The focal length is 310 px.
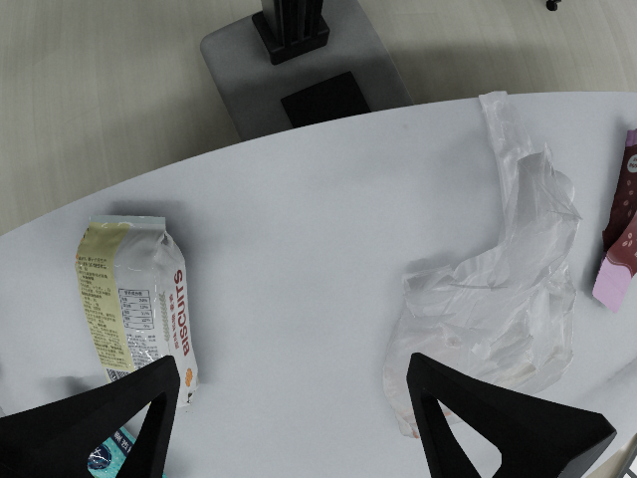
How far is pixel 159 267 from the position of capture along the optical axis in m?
0.19

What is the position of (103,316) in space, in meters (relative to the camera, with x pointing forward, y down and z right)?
(0.178, 0.056, -0.151)

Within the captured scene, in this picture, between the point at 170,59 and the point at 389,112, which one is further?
the point at 170,59

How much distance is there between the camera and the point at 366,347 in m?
0.25

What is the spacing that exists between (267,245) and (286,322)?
63 millimetres

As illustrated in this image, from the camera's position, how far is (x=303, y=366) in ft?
0.81

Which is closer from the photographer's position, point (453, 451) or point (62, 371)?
point (453, 451)

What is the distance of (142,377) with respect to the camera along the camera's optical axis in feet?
0.25

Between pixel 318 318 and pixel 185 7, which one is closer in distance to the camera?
pixel 318 318

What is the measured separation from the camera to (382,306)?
24.1 centimetres

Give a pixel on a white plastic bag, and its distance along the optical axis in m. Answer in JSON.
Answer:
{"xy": [513, 298], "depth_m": 0.196}

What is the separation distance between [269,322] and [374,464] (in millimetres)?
214

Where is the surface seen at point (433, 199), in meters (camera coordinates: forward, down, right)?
(0.229, -0.030, 0.089)

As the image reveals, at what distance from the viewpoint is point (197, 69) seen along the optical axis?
2.814ft

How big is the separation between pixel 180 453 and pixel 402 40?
1190 mm

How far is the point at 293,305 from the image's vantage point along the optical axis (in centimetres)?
23.6

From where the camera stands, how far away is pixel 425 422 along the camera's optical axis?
0.299ft

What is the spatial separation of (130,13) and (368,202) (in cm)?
122.4
